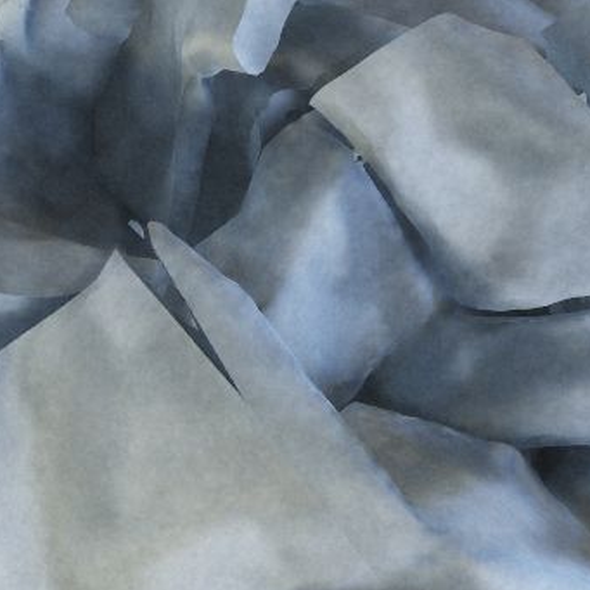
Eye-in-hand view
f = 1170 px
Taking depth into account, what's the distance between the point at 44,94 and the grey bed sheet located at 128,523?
126 mm
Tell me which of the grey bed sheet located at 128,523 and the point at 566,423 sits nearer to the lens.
the grey bed sheet located at 128,523
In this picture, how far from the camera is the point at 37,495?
218 mm
